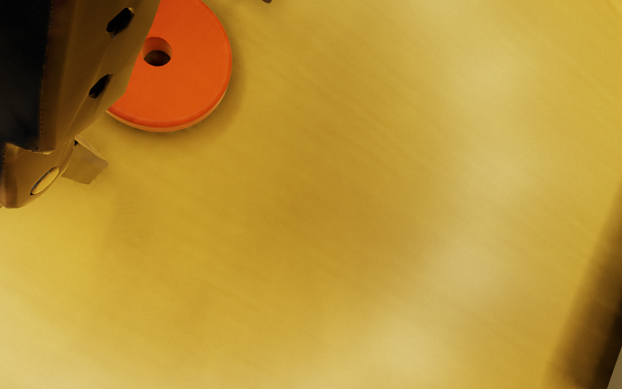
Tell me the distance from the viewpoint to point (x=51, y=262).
11.5 centimeters.
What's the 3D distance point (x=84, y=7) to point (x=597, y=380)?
19.3 centimeters.
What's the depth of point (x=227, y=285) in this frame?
12.6 centimeters.
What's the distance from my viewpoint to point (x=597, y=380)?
15.9 centimeters.
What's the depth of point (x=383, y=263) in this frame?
13.9 centimeters.
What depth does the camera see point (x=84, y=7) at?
3.0 centimeters.
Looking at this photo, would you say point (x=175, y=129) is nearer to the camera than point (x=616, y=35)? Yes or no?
Yes.
